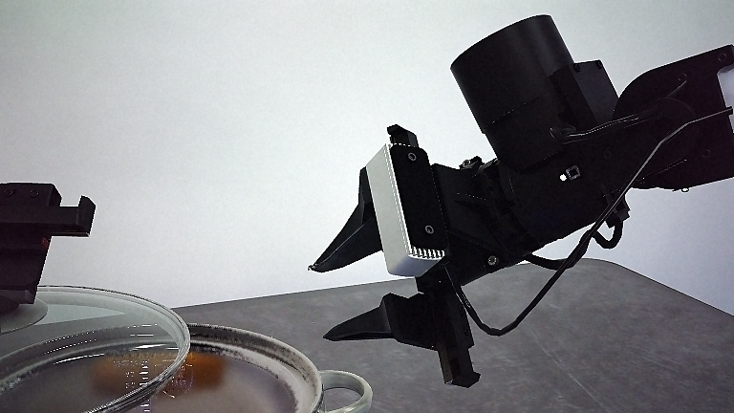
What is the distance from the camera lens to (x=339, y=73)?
1.185 m

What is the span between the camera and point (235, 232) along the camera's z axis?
3.864 ft

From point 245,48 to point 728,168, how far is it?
2.518ft

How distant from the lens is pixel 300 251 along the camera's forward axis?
121.9 cm

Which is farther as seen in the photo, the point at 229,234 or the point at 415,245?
the point at 229,234

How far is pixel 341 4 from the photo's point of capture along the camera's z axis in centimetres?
116.6

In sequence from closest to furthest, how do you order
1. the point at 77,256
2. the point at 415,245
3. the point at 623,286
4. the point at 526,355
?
the point at 415,245 < the point at 526,355 < the point at 77,256 < the point at 623,286

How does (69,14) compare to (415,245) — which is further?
(69,14)

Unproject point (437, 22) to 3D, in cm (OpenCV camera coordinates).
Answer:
(9.0, -23.5, 122.3)

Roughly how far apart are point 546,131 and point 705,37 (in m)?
1.014

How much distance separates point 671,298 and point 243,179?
22.05 inches

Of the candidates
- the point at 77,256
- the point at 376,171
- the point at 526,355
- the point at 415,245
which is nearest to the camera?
the point at 415,245

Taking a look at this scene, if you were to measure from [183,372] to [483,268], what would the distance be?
290mm

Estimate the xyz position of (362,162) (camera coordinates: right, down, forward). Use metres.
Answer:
(-0.006, -0.057, 1.225)

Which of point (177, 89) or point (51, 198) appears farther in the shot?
point (177, 89)

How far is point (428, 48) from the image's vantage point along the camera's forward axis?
4.024 ft

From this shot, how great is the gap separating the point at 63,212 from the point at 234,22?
67.0 cm

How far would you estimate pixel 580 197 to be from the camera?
496mm

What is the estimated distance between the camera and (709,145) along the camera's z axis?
17.90 inches

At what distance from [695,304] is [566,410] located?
0.375 m

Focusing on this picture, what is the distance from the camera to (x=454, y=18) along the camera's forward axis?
1232mm

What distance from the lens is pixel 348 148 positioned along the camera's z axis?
1.213 m

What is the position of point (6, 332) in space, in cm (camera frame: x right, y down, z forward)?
(-20.2, 7.0, 53.6)
